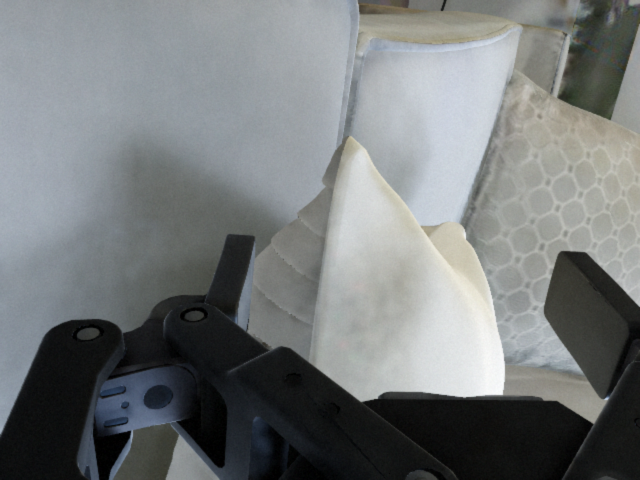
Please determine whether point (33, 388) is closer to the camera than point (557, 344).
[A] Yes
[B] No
A
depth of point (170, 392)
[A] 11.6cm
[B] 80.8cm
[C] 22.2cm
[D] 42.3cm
A
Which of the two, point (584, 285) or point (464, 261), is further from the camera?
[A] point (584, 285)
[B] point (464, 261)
B
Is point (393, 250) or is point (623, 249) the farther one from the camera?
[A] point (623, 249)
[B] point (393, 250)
A
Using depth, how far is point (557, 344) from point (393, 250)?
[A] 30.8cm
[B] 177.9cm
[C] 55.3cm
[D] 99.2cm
D
